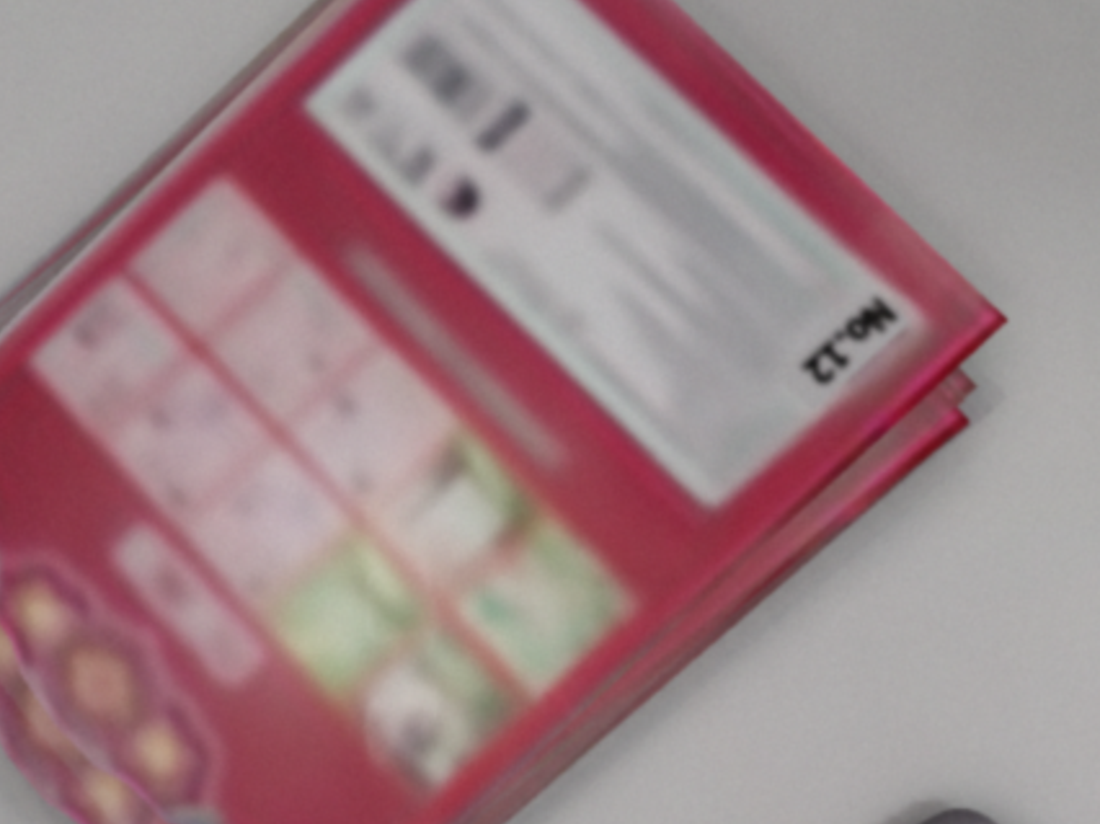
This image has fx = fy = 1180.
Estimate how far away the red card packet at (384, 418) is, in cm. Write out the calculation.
Real span ≈ 19.5 cm
Endpoints: (41, 733), (766, 69)
Span in the image = √((766 − 41)² + (733 − 69)²) = 983 px
Depth = focal length × real span ÷ span in the image = 1180 × 19.5 ÷ 983 = 23.4 cm
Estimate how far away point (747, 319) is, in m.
0.223
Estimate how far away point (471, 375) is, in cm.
23.0
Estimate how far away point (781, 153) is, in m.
0.224
